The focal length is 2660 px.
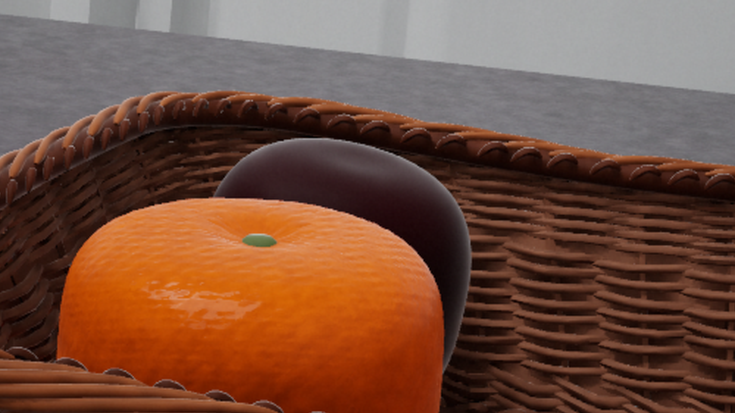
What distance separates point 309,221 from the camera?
1.718 ft

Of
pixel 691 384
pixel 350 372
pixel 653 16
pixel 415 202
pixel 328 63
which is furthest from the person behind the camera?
pixel 653 16

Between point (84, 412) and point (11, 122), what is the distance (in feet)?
1.260

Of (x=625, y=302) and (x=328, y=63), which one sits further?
(x=328, y=63)

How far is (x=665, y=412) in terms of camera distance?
60.2 centimetres

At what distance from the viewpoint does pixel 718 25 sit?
1691mm

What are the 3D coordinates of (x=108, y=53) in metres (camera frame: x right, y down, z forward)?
(-0.089, -0.052, 0.912)

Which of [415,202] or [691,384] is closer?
[415,202]

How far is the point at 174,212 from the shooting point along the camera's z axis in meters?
0.522

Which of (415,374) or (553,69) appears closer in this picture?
(415,374)

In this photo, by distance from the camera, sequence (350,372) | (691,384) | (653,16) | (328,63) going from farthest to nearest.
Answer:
(653,16)
(328,63)
(691,384)
(350,372)

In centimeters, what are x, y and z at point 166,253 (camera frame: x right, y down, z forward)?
(-3.8, 0.9, 49.9)

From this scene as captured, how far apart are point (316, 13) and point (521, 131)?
33.42 inches

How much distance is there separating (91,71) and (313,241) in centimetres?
38.9

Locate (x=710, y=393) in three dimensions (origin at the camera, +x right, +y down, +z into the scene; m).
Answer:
(0.078, 0.042, 0.604)

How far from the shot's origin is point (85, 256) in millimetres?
509

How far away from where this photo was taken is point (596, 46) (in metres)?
1.693

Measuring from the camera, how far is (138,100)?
613mm

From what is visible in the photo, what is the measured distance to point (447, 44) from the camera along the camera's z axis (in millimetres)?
1697

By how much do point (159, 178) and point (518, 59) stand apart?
109.9 centimetres

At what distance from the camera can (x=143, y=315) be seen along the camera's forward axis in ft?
1.601

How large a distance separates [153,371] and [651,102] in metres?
0.460

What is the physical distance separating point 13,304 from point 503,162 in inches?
5.04
